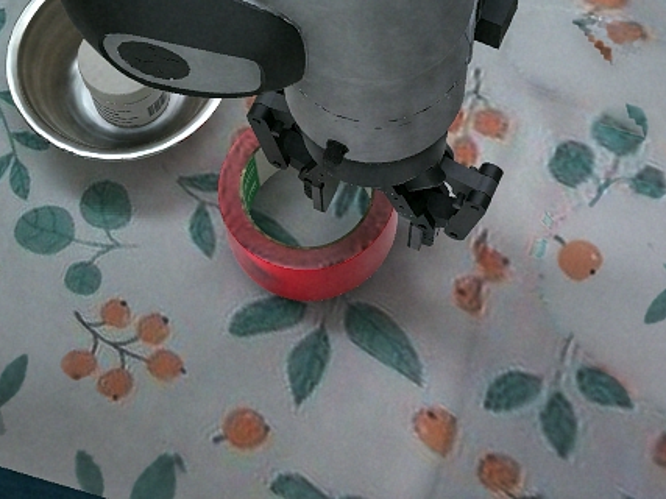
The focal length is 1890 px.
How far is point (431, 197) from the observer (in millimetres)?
1025

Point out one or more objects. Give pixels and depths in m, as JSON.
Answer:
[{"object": "white lidded jar", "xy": [155, 105], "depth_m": 1.135}, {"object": "red tape roll", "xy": [320, 275], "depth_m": 1.071}]

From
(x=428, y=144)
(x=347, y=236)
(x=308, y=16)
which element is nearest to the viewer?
(x=308, y=16)

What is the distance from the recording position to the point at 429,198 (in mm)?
1025

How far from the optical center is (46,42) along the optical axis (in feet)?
3.762

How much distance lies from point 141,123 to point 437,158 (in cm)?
25.8

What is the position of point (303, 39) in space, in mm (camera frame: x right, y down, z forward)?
(-12, -88, 798)

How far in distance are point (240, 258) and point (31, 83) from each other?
16.7 centimetres

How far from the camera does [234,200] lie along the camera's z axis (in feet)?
3.550

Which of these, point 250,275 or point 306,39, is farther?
point 250,275

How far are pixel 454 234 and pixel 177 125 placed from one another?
0.717 ft

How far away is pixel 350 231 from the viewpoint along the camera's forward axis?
3.516ft

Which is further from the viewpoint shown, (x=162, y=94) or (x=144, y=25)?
(x=162, y=94)

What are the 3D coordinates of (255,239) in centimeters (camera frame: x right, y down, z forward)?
(-4.4, -0.6, 107.2)

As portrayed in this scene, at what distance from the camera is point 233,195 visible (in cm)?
108.3

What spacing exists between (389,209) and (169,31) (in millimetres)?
314

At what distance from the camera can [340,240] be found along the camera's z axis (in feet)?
3.510

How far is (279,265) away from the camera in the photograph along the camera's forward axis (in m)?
1.065
